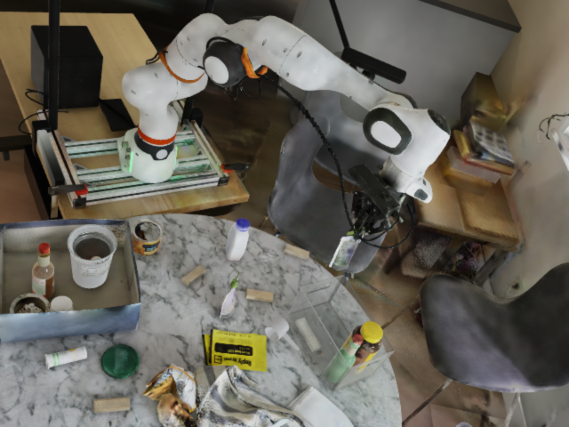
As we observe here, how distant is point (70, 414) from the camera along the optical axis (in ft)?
4.10

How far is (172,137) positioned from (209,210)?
0.30m

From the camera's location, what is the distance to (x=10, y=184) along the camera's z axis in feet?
8.52

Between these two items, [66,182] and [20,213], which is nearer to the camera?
[66,182]

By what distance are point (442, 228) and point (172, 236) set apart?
1400mm

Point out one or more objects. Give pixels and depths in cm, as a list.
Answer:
- crumpled orange bag [182, 382]: 129.5 cm
- white bottle [232, 245]: 162.6 cm
- cloth [218, 399]: 131.1 cm
- chair [505, 362]: 213.0 cm
- green round lid [113, 365]: 134.8 cm
- puree pouch [230, 297]: 148.9 cm

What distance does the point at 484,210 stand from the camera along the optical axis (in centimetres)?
273.5

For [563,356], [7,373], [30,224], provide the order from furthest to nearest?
[563,356] > [30,224] > [7,373]

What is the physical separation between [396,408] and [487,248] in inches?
69.43

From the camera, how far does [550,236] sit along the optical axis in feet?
8.33

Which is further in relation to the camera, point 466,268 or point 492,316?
point 466,268

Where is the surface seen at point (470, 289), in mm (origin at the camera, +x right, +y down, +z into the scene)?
(747, 305, 2302)

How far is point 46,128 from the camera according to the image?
1794mm

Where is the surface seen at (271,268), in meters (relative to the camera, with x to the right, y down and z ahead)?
(-0.038, 0.162, 1.703)

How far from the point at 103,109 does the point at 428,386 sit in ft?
5.73

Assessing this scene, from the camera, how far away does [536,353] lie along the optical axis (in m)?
2.14

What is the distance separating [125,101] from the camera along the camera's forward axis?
2.09m

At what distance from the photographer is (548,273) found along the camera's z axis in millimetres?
2214
